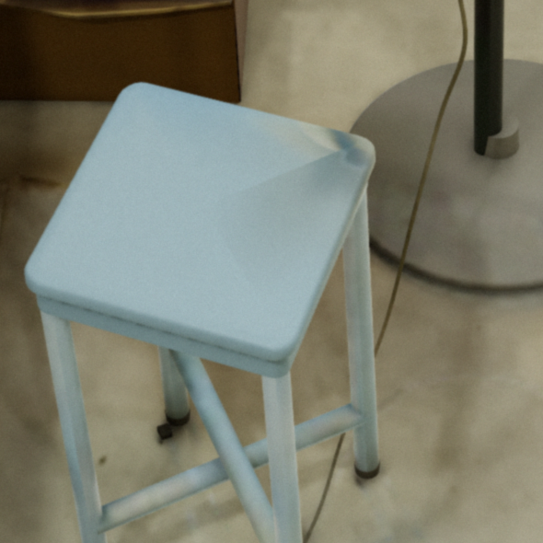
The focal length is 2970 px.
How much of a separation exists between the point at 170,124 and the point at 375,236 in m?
0.73

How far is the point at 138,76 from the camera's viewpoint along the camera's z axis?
4269mm

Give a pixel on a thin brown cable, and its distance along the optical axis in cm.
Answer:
(463, 50), 378.8 cm

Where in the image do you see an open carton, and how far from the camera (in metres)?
(64, 6), 4.120 metres

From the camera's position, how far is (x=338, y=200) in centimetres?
334.1

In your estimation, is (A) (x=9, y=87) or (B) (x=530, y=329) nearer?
(B) (x=530, y=329)

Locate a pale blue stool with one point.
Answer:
(149, 209)

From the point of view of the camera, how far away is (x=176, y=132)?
3.42m

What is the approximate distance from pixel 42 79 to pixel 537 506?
3.313ft

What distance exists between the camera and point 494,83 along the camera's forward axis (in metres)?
4.02

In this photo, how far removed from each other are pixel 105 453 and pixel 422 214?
573mm

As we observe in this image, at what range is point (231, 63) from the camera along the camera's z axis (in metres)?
4.24

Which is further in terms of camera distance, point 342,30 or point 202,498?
point 342,30

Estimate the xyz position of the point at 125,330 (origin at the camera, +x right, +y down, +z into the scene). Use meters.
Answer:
(-0.162, 0.066, 3.293)

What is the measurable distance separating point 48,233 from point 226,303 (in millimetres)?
230

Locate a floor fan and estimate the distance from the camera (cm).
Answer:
(490, 219), 408.1 cm

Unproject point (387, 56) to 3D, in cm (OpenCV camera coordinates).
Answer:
(17.1, -31.6, 435.4)

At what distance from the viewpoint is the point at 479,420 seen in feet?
12.78

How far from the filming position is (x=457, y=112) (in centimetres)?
421.4

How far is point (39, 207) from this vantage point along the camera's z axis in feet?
13.71
